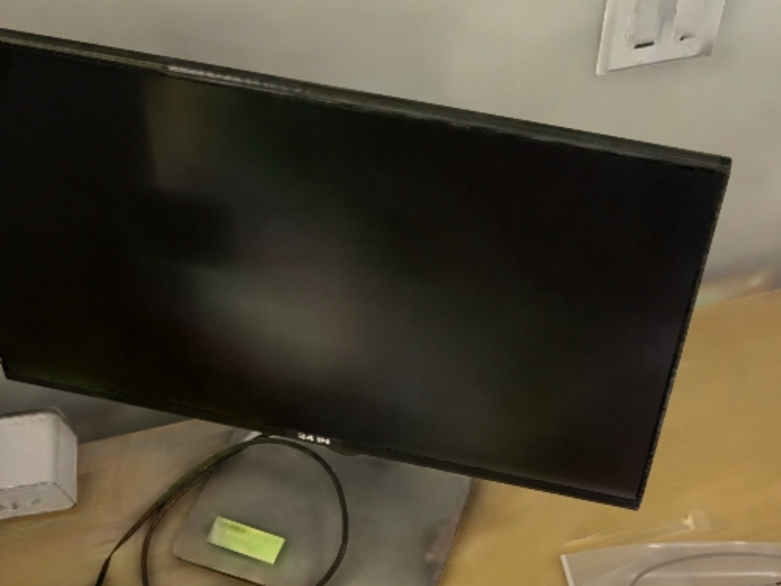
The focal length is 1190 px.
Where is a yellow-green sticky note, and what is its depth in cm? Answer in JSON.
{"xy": [231, 538], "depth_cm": 107.3}
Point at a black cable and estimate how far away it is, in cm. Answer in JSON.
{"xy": [213, 460], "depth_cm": 110.5}
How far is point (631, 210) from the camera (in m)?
0.726
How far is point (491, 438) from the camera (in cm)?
91.0
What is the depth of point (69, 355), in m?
0.945
